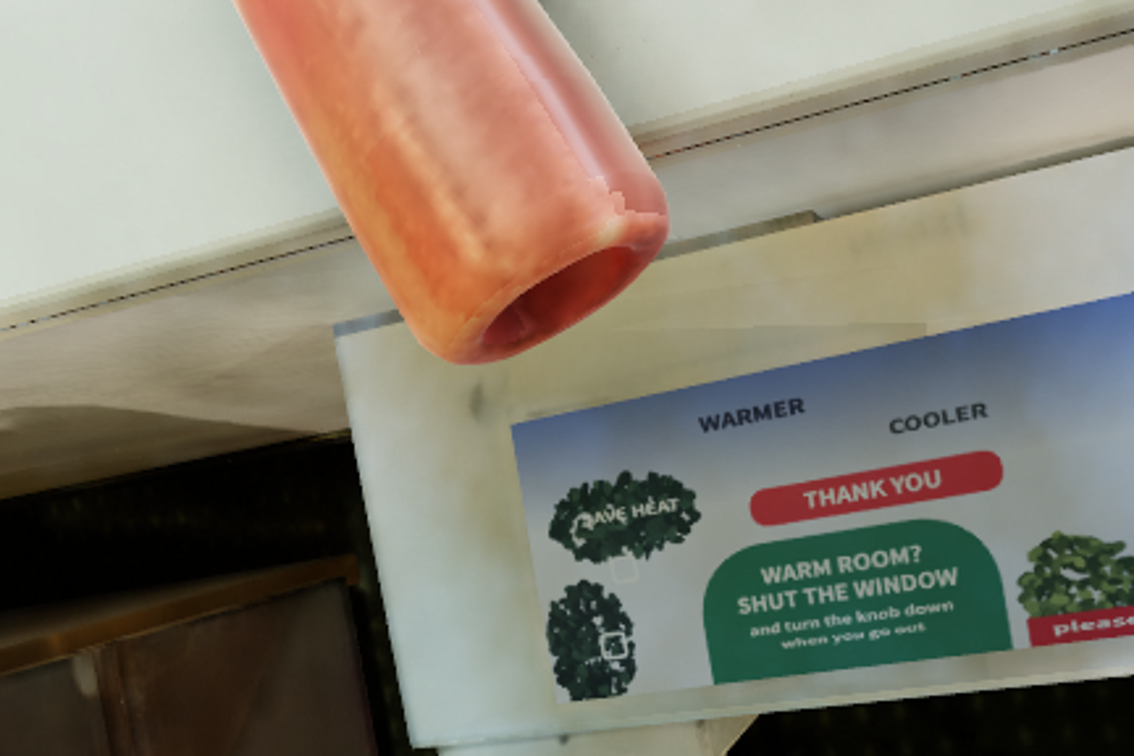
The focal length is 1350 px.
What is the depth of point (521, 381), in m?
0.36
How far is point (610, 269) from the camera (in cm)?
16.3
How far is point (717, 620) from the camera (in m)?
0.34
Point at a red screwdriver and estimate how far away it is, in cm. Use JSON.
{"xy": [542, 171], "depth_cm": 14.3}
